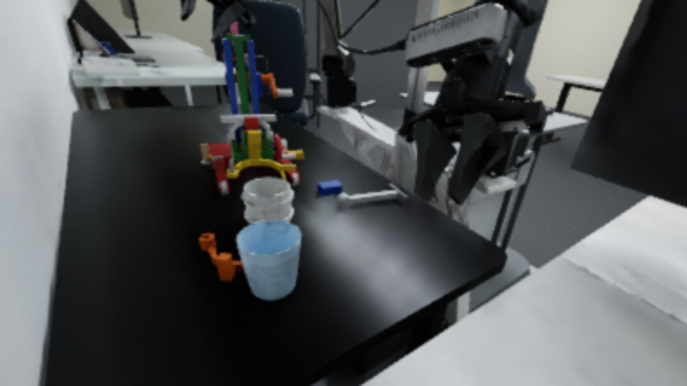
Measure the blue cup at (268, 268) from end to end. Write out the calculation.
Actual size ≈ 10.1 cm
Opposite edges: (268, 220), (268, 299)
Apparent size = 299 − 220 = 79 px
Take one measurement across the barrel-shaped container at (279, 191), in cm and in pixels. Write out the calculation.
Actual size ≈ 7.5 cm
Opposite edges: (242, 201), (292, 198)
Apparent size = √((292 − 242)² + (201 − 198)²) = 50 px
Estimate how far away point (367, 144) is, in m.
1.069
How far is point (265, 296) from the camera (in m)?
0.402
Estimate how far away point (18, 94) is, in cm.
49.9
